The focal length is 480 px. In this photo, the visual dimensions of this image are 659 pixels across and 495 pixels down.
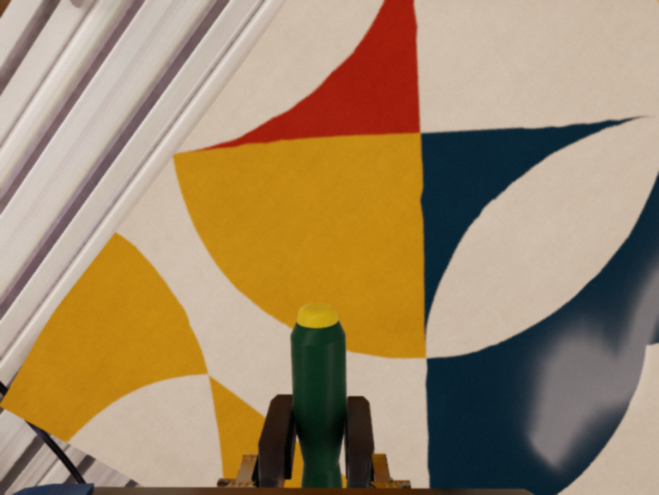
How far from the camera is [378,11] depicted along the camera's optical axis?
0.30m

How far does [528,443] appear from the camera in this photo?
0.38 meters

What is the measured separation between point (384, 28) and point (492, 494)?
0.958 ft

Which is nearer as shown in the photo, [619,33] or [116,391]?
[619,33]

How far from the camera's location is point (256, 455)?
0.16 meters

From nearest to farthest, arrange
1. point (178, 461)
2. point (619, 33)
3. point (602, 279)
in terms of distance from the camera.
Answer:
point (619, 33) → point (602, 279) → point (178, 461)

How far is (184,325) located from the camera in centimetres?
35.1

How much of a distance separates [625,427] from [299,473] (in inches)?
10.27

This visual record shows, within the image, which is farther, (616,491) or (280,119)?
(616,491)

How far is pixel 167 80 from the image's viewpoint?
1.049 feet

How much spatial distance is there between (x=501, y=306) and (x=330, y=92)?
19.4cm

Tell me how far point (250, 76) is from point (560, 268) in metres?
0.25

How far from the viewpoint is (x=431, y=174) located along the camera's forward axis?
327 mm

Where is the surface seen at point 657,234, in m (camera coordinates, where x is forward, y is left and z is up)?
(0.338, -0.232, 0.009)

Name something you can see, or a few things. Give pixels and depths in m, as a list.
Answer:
- screwdriver (308, 352): 0.179 m

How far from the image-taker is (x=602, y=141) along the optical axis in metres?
0.32

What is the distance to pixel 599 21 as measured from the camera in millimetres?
302

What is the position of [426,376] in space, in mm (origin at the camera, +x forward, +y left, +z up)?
(366, -74, -98)
